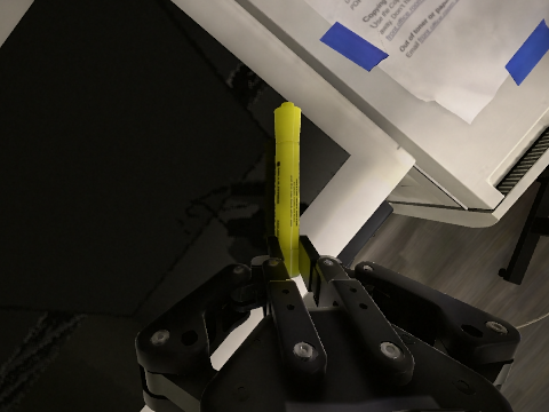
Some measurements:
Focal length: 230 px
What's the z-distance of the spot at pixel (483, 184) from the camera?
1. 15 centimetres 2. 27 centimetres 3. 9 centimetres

2.

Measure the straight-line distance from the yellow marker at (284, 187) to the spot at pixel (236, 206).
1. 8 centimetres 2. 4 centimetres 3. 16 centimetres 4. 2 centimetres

1.

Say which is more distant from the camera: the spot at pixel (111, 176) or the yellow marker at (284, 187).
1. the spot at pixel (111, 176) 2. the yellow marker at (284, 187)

1.

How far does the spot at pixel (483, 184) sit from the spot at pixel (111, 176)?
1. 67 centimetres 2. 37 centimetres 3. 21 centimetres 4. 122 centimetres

2.

